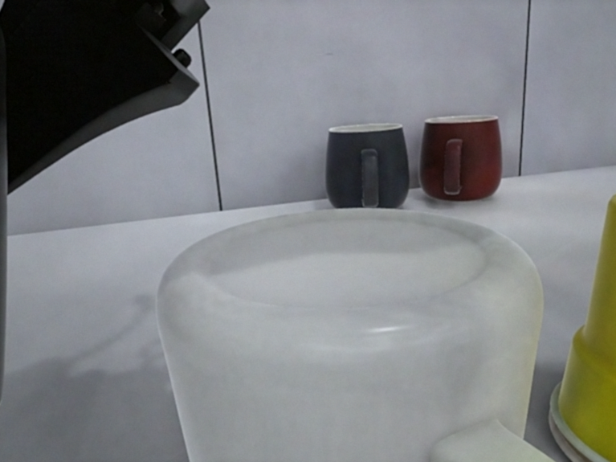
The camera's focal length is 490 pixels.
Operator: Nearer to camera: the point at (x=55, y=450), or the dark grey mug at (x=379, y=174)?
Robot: point at (x=55, y=450)
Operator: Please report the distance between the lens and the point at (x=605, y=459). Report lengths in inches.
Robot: 6.3
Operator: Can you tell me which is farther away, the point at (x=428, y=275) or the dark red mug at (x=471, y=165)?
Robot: dark red mug at (x=471, y=165)
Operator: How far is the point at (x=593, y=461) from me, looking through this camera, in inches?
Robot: 6.4
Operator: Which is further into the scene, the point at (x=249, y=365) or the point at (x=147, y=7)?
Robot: point at (x=147, y=7)
